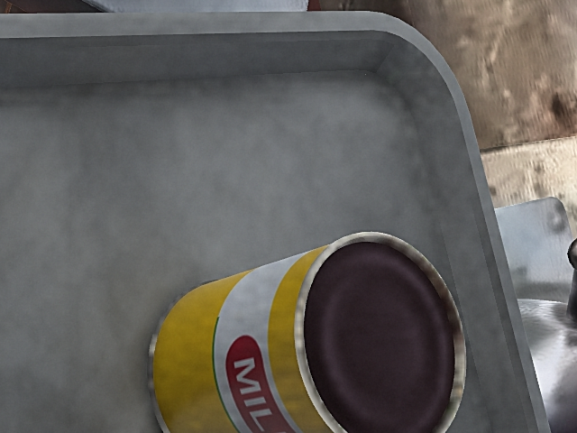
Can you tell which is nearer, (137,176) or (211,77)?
(137,176)

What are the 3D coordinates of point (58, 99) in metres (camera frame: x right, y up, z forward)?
(-0.083, 0.042, 0.467)

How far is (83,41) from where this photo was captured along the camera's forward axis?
46.1 centimetres

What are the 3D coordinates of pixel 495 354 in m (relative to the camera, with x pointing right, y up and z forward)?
(0.091, -0.061, 0.570)

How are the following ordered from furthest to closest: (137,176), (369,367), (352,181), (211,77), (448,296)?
1. (352,181)
2. (211,77)
3. (137,176)
4. (448,296)
5. (369,367)

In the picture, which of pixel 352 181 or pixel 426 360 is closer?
pixel 426 360

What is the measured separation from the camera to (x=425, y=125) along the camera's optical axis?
1.908 ft

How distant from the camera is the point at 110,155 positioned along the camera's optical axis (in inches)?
18.76

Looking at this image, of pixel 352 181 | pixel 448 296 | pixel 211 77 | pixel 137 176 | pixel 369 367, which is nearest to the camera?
pixel 369 367

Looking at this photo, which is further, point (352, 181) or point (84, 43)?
point (352, 181)

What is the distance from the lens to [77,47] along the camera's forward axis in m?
0.461

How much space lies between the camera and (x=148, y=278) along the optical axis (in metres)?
0.475

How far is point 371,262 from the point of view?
431 millimetres

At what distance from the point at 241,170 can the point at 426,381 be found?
4.98 inches

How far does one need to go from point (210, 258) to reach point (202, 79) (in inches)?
2.81

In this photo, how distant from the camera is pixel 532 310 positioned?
756mm

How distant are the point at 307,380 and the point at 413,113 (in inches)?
8.39

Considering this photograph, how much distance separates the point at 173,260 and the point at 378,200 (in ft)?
0.372

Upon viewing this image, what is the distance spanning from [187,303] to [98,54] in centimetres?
9.5

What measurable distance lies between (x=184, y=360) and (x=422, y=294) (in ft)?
0.280

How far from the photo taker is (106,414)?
1.480ft

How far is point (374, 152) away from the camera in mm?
565

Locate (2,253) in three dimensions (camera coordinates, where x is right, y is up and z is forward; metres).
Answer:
(-0.097, -0.012, 0.440)
